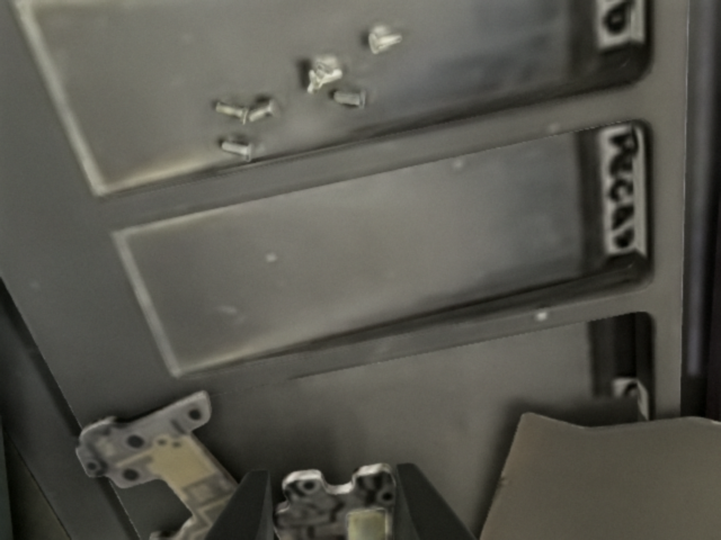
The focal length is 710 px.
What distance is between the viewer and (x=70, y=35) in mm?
82

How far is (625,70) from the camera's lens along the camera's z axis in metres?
0.091

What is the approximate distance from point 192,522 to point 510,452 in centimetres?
5.4

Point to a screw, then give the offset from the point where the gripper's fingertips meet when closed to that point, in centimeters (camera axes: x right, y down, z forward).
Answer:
(220, 106), offset (-1.3, -5.4, -2.3)

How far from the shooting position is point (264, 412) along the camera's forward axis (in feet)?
0.366

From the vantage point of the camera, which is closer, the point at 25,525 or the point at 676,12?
the point at 676,12

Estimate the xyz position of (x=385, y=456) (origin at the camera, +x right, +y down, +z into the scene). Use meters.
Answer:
(0.004, 0.031, 0.119)

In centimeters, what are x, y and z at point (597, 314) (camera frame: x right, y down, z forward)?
(3.5, 0.7, 10.4)

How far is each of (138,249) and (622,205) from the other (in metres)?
0.068

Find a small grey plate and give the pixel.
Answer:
[128,450]

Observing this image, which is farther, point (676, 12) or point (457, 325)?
point (457, 325)

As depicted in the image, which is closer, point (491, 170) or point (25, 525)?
point (491, 170)

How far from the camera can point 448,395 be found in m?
0.114

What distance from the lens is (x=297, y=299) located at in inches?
4.04

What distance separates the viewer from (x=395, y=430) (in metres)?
0.116

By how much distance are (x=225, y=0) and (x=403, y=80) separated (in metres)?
0.023

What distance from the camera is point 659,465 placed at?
0.382ft

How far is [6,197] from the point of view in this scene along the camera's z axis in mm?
90

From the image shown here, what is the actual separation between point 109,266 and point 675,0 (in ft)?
0.256
